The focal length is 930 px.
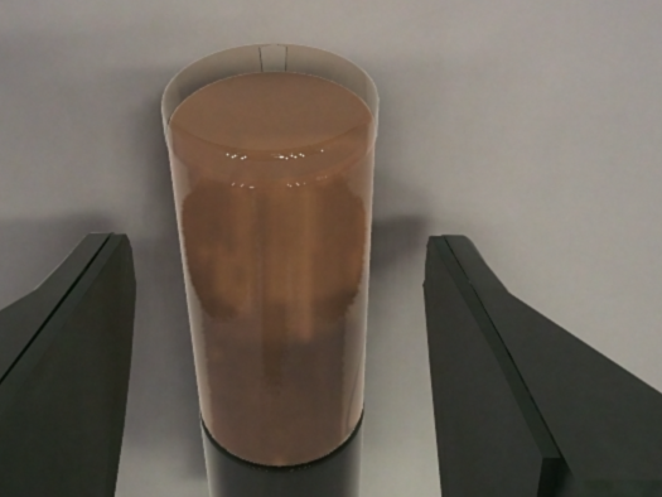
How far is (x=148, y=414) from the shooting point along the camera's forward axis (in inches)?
8.22

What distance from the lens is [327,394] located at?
161 millimetres

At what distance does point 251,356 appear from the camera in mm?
151

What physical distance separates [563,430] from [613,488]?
1.0 centimetres

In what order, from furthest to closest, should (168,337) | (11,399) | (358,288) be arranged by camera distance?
1. (168,337)
2. (358,288)
3. (11,399)

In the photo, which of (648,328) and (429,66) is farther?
(648,328)

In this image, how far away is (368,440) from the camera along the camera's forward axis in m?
0.216

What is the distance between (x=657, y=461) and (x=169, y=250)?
105 mm

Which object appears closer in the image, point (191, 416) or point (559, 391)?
point (559, 391)

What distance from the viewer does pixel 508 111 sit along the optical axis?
0.159m

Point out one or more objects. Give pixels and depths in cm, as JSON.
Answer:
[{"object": "tan makeup tube", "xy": [279, 169], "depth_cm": 12.7}]

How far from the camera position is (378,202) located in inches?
6.73

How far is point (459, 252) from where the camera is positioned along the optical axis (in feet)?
0.500

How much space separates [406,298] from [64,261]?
0.071 meters

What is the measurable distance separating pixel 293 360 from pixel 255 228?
2.8 cm

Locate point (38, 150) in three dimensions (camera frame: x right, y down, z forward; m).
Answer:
(-0.051, -0.017, 0.162)

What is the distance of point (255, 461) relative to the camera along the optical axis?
169 mm

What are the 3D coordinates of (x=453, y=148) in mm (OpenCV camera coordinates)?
(21, -18, 163)
